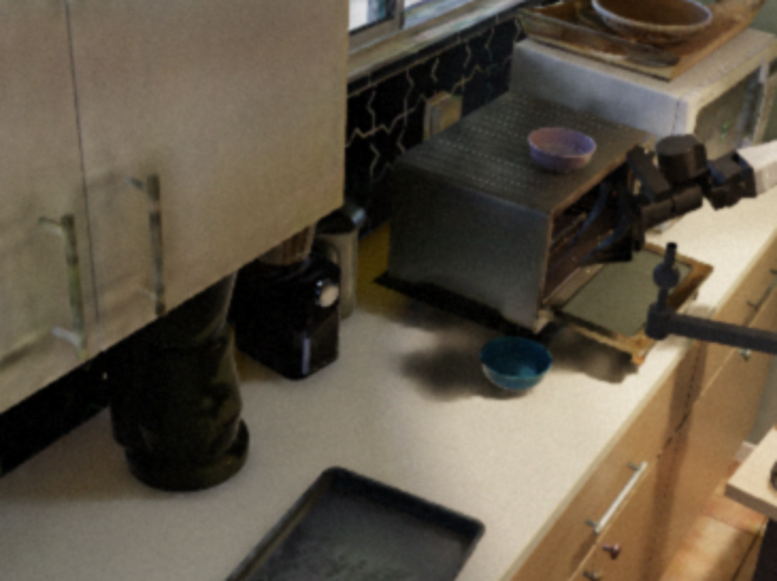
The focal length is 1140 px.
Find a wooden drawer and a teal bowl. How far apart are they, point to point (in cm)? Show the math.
Wooden drawer: at (660, 422), depth ≈ 204.4 cm
Teal bowl: at (528, 356), depth ≈ 188.1 cm
Difference across the image ≈ 26.9 cm
Depth difference = 204.4 - 188.1 = 16.3 cm
Straight-line distance = √(difference across the image² + depth difference²) = √(26.9² + 16.3²) = 31.5 cm
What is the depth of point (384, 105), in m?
2.088
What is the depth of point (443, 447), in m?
1.682
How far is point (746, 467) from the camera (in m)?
1.970
